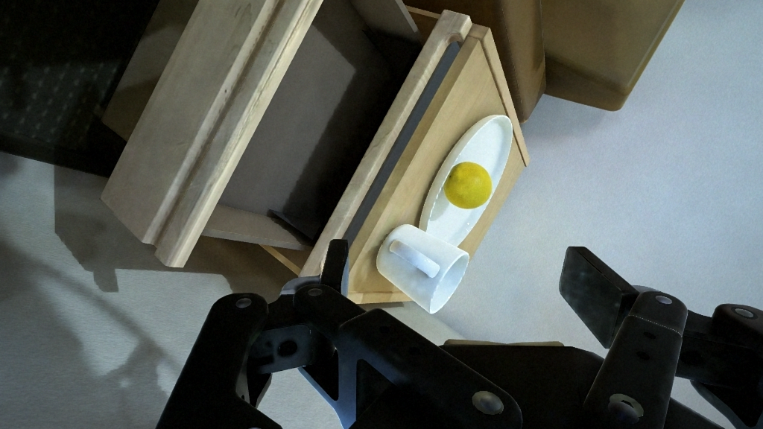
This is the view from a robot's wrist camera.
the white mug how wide Approx. 0.083 m.
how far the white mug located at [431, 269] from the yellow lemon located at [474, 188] Approx. 0.150 m.
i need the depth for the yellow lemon Approx. 0.531 m.
